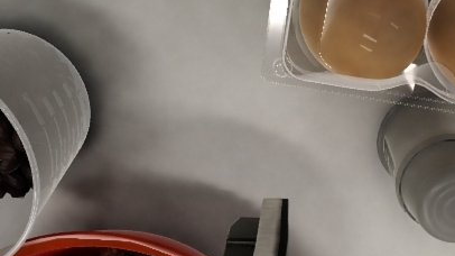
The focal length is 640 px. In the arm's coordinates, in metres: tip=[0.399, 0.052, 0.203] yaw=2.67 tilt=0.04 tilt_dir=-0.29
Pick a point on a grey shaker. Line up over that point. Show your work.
Grey shaker: at (446, 181)
Where the gripper would land: (381, 100)
Error right in the image: about 0.016 m
Error up in the image: about -0.007 m
Image right, in the arm's axes = (cos(yaw), sin(yaw)) = (cos(2.67), sin(2.67)) = (-0.891, 0.454)
Image up, in the arm's axes = (-sin(yaw), cos(yaw)) = (-0.454, -0.891)
Move = error right * image right + error up * image up = 0.016 * (-0.891, 0.454) + (-0.007) * (-0.454, -0.891) = (-0.011, 0.014) m
Target = tip + move = (0.399, 0.052) + (-0.011, 0.014) = (0.388, 0.066) m
Distance to move = sqrt((-0.011)^2 + 0.014^2) = 0.018 m
Lined up to begin with (within 0.02 m)? 0.018 < 0.02, so yes
